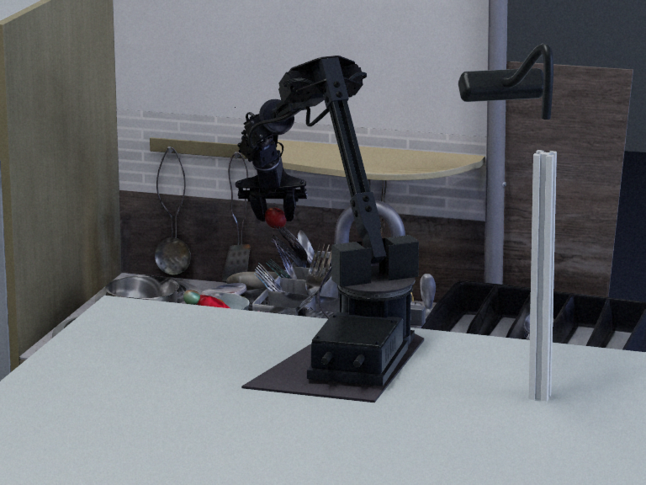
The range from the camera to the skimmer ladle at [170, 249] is 386 centimetres.
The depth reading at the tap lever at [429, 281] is 360 centimetres.
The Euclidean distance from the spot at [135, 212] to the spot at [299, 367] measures 86 centimetres.
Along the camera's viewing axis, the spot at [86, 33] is 368 centimetres out.
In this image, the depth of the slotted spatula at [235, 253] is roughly 383 centimetres.
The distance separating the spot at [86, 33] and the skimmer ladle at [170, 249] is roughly 39 centimetres.
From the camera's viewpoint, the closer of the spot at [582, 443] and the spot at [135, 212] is the spot at [582, 443].
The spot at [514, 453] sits 281 centimetres from the camera.
